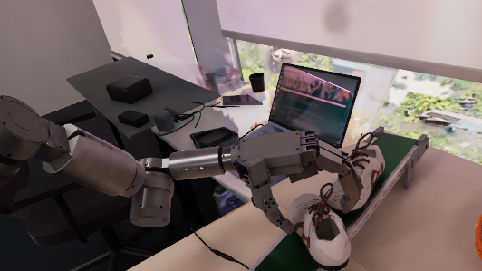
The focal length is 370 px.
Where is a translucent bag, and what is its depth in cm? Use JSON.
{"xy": [225, 72], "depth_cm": 188.3}
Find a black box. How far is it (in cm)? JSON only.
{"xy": [127, 89], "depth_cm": 184.9}
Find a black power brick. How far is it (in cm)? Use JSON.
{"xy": [131, 116], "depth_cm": 166.4}
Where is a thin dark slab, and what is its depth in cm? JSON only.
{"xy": [246, 100], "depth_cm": 164.8}
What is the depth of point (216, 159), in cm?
62.0
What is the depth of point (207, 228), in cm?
83.4
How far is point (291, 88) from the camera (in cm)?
129.5
